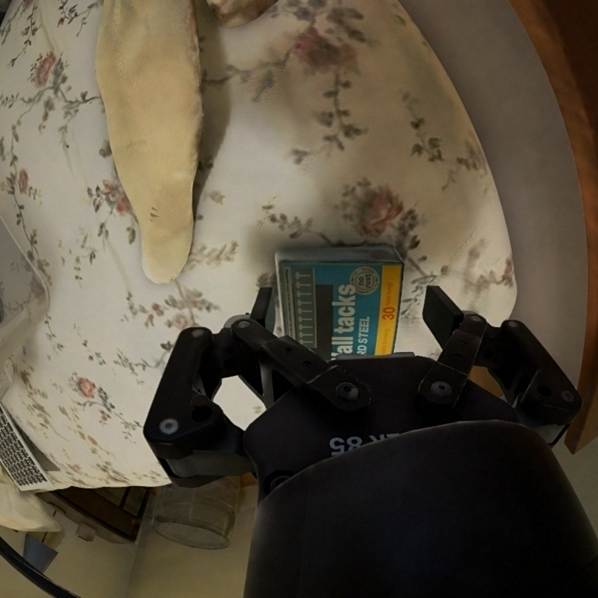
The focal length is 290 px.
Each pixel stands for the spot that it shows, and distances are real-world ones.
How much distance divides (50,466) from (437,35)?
2.895 feet

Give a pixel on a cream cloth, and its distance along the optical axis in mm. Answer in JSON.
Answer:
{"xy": [161, 55], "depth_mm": 104}

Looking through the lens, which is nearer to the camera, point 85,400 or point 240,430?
point 240,430

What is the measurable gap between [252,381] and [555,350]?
0.935 ft

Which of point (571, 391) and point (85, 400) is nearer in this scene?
point (571, 391)

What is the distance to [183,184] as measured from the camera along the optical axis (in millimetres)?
156

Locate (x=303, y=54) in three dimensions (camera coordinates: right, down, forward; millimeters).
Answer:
(3, -160, 146)

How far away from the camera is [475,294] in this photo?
223mm

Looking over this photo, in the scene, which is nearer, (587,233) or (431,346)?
(587,233)

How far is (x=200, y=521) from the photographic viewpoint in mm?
1032

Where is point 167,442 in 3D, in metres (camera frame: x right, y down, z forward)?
(-0.034, 0.037, 0.064)

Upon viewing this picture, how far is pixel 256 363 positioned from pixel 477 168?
8.06 inches

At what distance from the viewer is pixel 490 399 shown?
0.247ft

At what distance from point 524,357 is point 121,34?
278 mm

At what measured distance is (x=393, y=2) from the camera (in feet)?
0.420

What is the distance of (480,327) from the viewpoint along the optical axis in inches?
4.21

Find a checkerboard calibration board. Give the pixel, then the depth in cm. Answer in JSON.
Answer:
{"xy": [11, 452], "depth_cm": 36.2}

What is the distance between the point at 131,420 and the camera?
28.5 cm

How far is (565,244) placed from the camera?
14.4 cm
